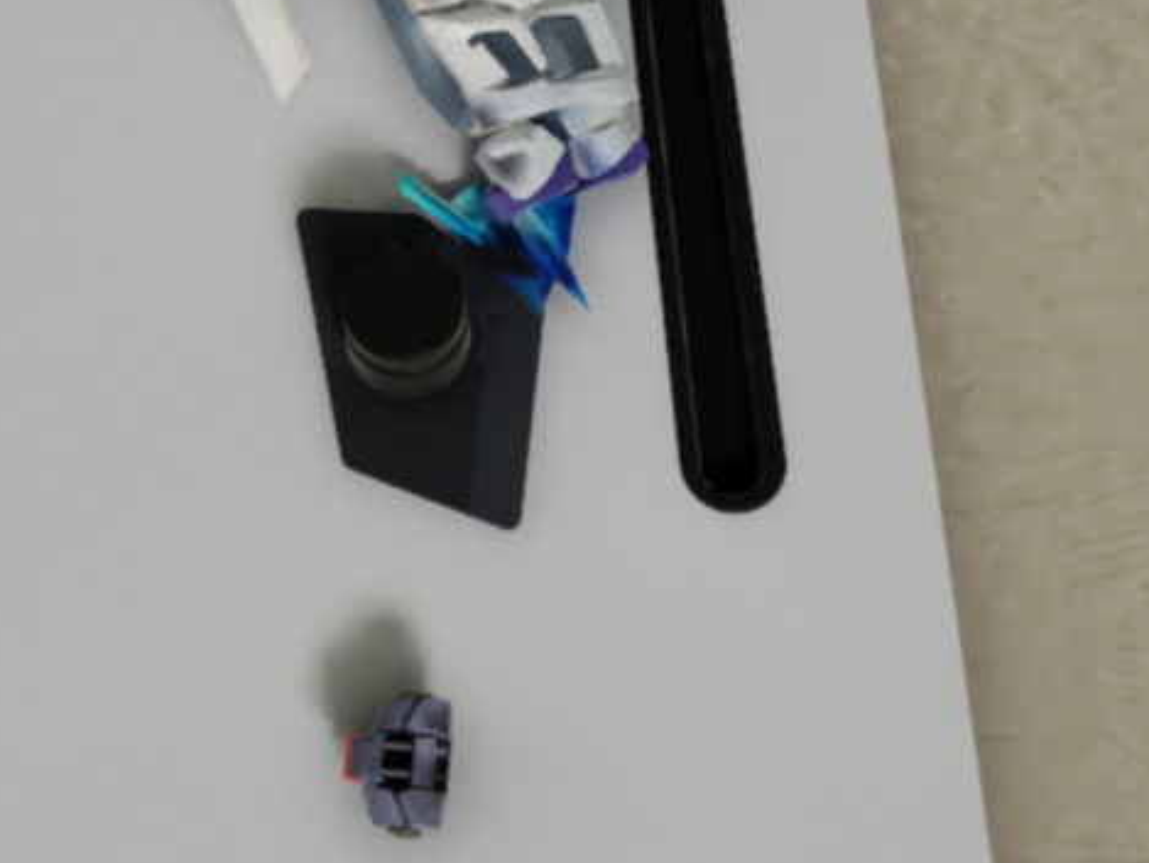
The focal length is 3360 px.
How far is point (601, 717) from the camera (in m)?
0.78
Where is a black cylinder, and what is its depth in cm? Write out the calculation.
Pixel: (427, 302)
Edges: (343, 326), (467, 313)
Apparent size = sqrt((467 - 343)^2 + (326 - 313)^2) = 125 px
Real size ≈ 2.9 cm
Distance from the camera = focal length * real size / apparent size = 3360 * 2.9 / 125 = 78.0 cm
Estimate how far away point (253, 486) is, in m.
0.80
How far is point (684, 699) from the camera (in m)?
0.78
